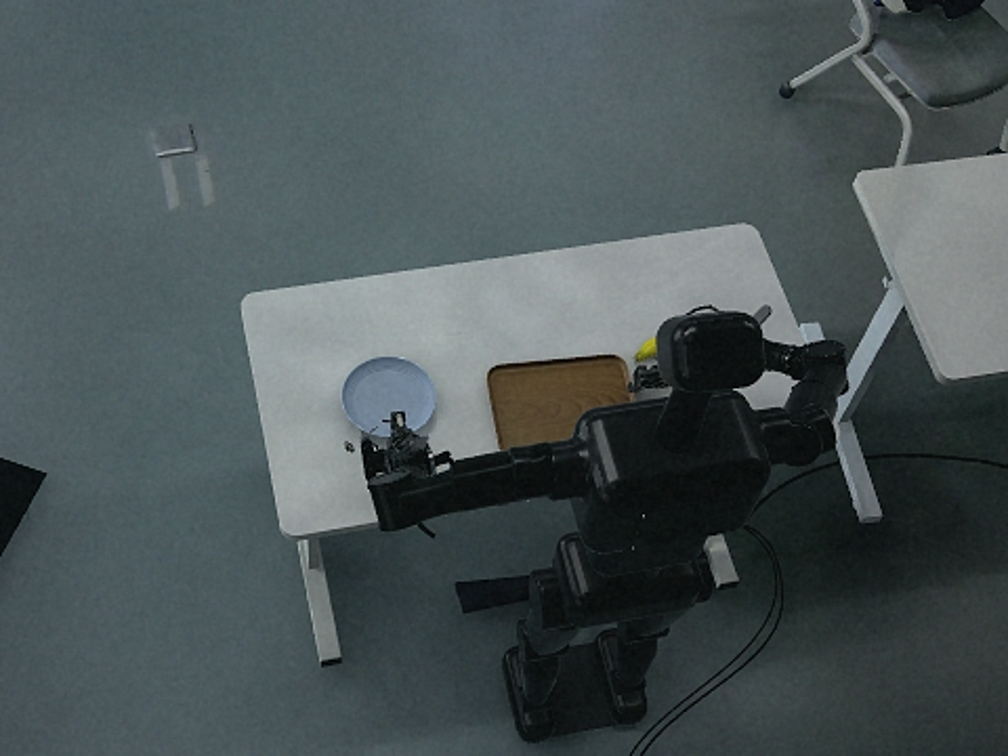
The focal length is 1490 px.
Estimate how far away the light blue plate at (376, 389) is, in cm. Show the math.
True span: about 20.0 cm
Edge pixels: (340, 396), (436, 396)
Span in pixels = 436 - 340 = 96 px
Distance = focal length * true span / span in pixels = 1490 * 20.0 / 96 = 310.4 cm
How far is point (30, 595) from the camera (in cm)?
360.4
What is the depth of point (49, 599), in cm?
360.3
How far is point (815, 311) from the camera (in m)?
4.274
